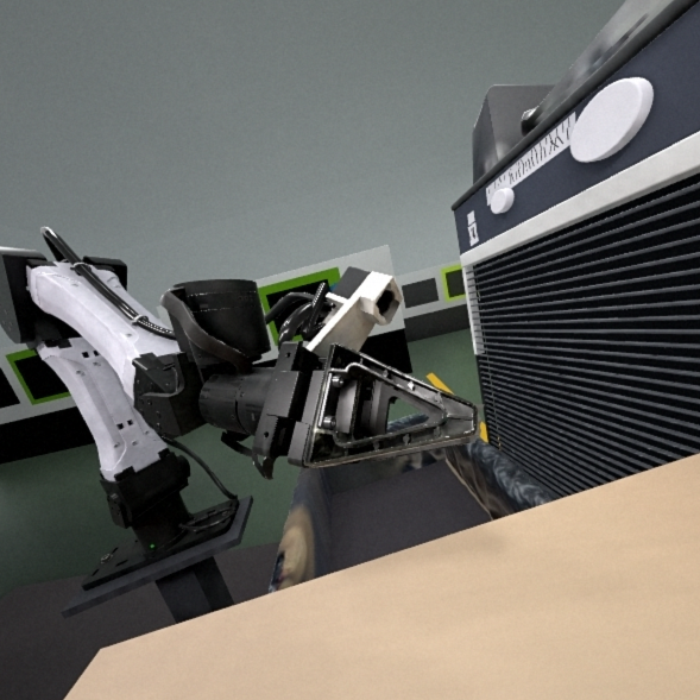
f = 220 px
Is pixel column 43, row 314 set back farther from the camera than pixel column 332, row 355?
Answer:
yes
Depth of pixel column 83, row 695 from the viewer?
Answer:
approximately 3.5 inches
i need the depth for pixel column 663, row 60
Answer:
approximately 7.3 inches
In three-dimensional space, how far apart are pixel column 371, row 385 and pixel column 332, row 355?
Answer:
approximately 2.7 inches
